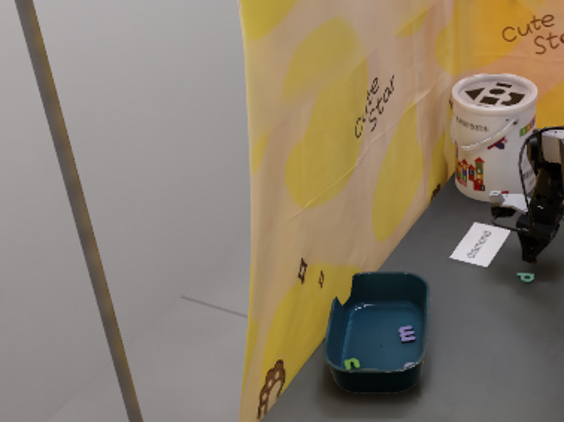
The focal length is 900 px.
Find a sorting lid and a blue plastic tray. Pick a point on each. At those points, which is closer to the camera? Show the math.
Sorting lid: pixel (464, 105), depth ≈ 185.5 cm
Blue plastic tray: pixel (364, 336), depth ≈ 157.6 cm
Compare the depths: 157.6 < 185.5
Closer: blue plastic tray
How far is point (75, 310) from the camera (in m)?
2.489
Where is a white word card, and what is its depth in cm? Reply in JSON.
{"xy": [472, 249], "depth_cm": 178.6}
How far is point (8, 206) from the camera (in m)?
2.225
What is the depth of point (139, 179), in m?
2.641
